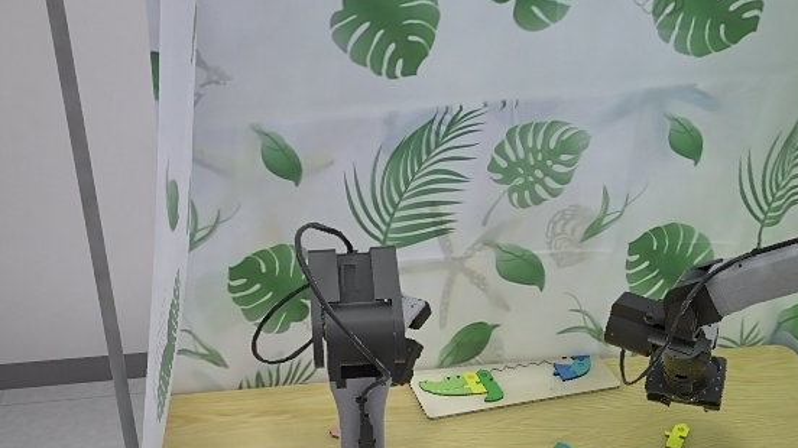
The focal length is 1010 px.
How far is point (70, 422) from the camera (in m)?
2.733
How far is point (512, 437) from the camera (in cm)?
150.2
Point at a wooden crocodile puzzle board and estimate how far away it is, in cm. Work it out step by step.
Pixel: (537, 377)
Opposite edges: (415, 396), (617, 378)
Apparent size = sqrt((617 - 415)^2 + (396 - 378)^2) = 203 px
Real size ≈ 32.9 cm
Distance from the camera = focal length * real size / apparent size = 1010 * 32.9 / 203 = 163.7 cm
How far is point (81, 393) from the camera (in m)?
2.852
